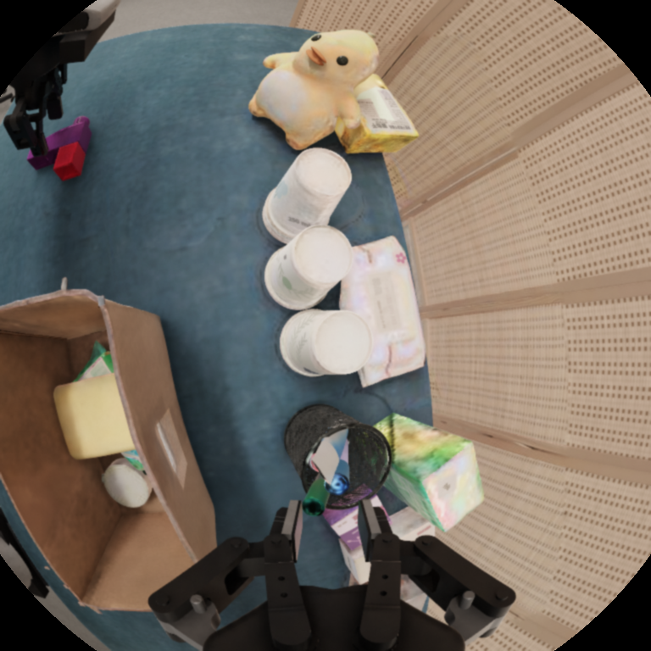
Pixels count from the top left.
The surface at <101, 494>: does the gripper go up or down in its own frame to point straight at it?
down

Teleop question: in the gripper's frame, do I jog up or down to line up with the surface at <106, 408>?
up

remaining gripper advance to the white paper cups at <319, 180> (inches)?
2.6 in

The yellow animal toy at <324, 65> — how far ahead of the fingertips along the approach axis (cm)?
5.1 cm

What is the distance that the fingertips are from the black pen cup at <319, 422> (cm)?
10.9 cm

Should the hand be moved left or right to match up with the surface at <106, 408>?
left

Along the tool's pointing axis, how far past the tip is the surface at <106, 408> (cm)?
4.3 cm

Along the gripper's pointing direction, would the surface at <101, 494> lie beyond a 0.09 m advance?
no

